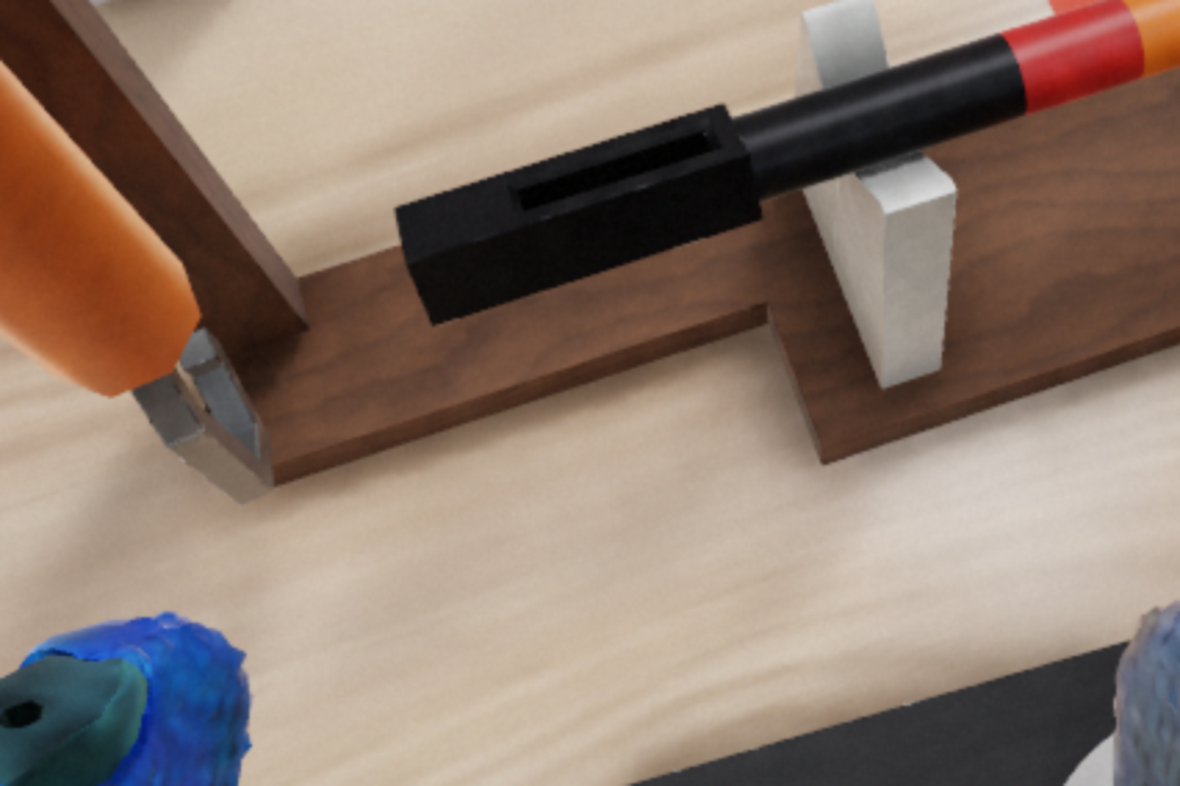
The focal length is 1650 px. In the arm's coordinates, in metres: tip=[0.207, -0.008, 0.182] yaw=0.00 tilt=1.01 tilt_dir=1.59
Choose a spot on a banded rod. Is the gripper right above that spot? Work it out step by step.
Banded rod: at (608, 228)
Spot straight below the gripper: (745, 781)
Gap right in the picture ≈ -0.016 m
Gap up in the picture ≈ 0.064 m
Picture right, in the arm's axes = (cos(yaw), sin(yaw)) = (cos(0.00), sin(0.00)) = (1.000, 0.000)
Picture up, in the arm's axes = (-sin(yaw), cos(yaw)) = (0.000, 1.000)
Move = gap right * picture right + gap up * picture up = -0.016 * (1.000, 0.000) + 0.064 * (0.000, 1.000) = (-0.016, 0.064) m
Goal = tip + move = (0.207, -0.008) + (-0.016, 0.064) = (0.191, 0.056) m
Length of the move = sqrt((-0.016)^2 + 0.064^2) = 0.066 m
Lined up (within 0.02 m)? 0.066 >= 0.02, so no
